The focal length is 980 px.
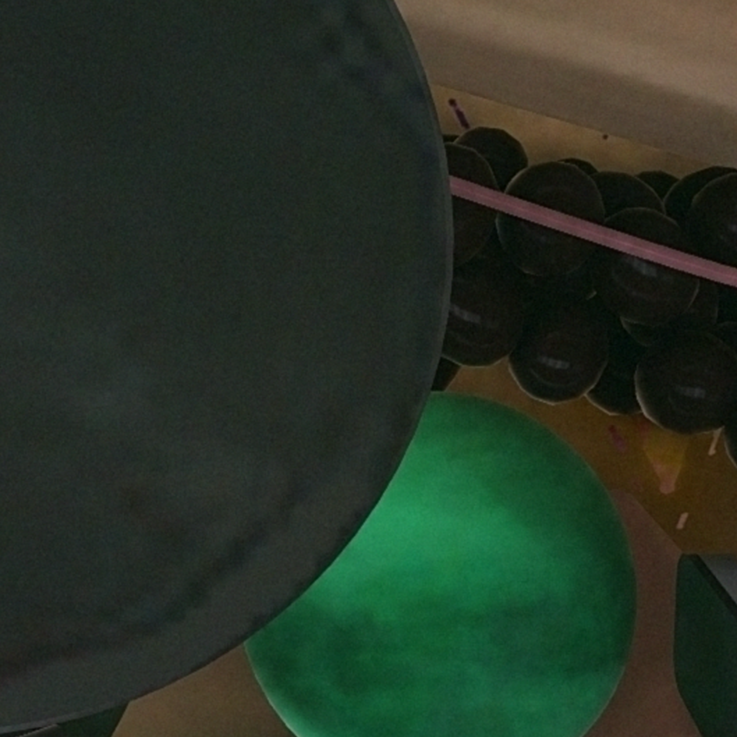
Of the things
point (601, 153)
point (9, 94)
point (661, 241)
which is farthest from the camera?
point (601, 153)

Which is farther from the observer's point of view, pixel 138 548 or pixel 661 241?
pixel 661 241

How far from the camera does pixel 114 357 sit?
64 mm

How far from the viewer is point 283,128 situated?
0.065 metres

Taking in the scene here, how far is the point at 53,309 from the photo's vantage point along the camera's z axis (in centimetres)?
6.2

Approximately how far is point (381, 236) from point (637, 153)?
0.171 metres

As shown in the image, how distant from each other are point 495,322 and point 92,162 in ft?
0.348

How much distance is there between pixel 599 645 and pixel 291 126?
100mm

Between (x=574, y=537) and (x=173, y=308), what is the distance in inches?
3.56

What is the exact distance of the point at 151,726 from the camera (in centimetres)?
16.9

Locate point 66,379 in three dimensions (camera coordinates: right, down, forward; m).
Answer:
(-0.019, 0.001, 0.063)

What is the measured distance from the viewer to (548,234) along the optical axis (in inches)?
6.15

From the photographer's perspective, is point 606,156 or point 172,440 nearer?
point 172,440

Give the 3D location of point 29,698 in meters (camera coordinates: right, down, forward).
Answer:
(-0.022, 0.022, 0.065)

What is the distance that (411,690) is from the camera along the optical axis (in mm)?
132

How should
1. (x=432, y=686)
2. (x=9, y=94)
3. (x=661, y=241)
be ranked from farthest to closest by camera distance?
(x=661, y=241) > (x=432, y=686) > (x=9, y=94)

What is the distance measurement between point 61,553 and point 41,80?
0.099ft

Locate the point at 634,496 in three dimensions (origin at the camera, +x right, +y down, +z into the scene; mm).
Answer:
(64, 31, 237)

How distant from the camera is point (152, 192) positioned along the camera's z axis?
63 mm

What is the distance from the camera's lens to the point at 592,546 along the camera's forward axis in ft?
0.462

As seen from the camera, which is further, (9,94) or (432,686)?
(432,686)

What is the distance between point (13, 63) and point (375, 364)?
30 millimetres

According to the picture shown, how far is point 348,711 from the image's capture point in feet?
0.447
